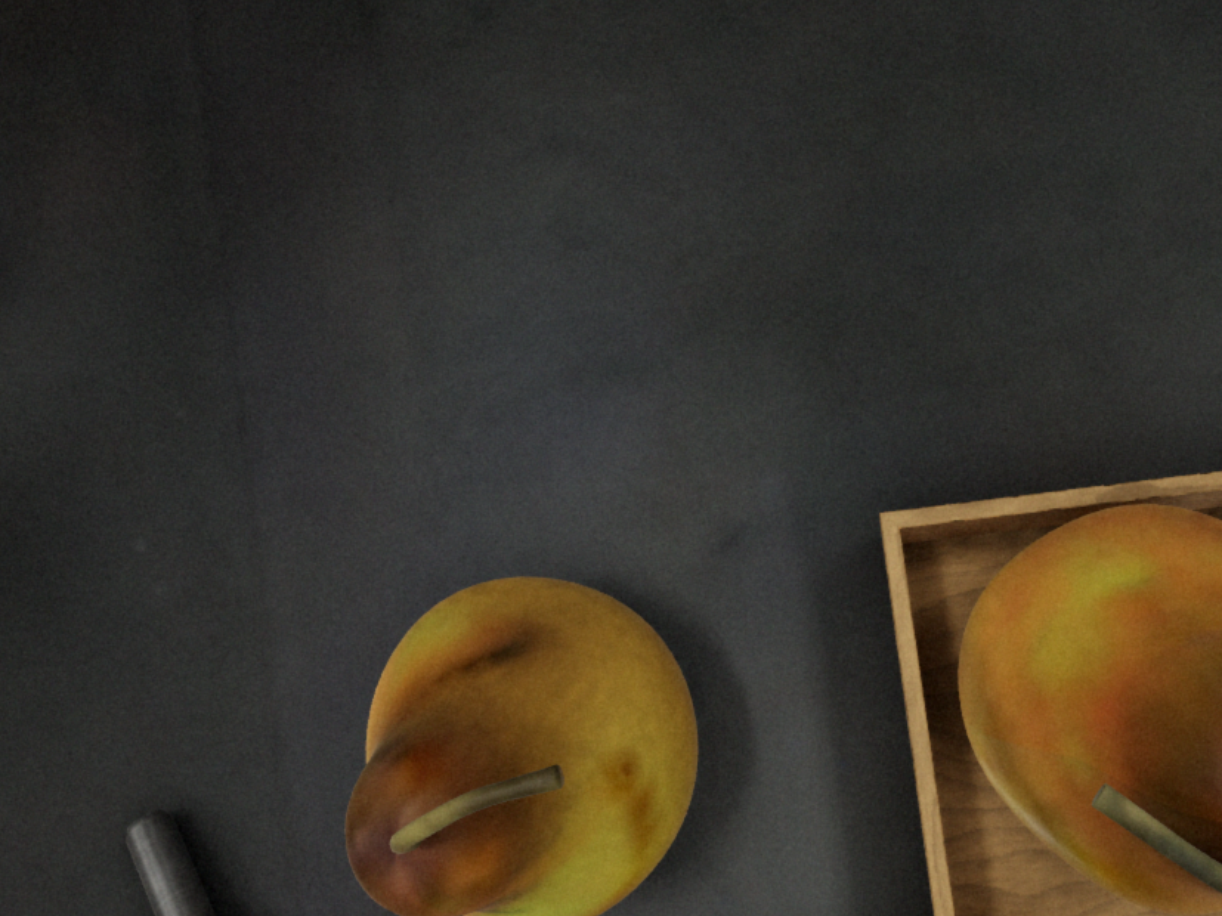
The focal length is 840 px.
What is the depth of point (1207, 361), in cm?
21.9
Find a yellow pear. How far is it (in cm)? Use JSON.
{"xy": [540, 752], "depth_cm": 16.0}
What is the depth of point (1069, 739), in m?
0.146
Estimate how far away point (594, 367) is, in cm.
24.9
